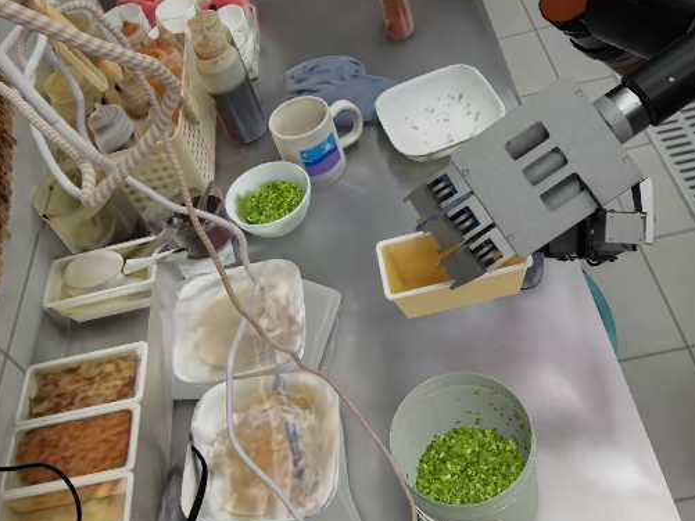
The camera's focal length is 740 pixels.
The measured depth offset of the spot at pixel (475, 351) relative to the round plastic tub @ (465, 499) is 5 inches.
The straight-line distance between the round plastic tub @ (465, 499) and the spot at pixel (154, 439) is 12 inches.
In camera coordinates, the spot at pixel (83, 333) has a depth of 35 inches.
